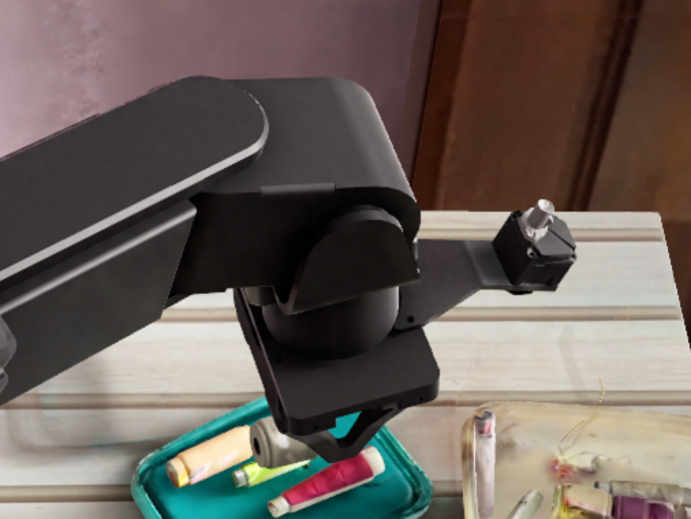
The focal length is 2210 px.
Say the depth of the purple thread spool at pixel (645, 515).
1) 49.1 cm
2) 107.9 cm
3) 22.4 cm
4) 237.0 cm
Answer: 2) 107.9 cm
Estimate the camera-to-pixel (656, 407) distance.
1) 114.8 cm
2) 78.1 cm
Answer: 1) 114.8 cm
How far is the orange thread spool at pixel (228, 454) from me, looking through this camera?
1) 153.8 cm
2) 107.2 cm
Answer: 2) 107.2 cm
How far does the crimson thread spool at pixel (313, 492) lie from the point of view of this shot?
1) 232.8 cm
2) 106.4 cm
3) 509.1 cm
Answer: 2) 106.4 cm
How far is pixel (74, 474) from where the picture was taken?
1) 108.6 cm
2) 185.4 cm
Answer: 1) 108.6 cm
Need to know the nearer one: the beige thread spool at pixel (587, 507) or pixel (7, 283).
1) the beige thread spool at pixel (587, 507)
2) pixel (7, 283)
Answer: 2) pixel (7, 283)
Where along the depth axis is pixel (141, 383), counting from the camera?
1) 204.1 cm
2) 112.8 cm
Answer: 2) 112.8 cm
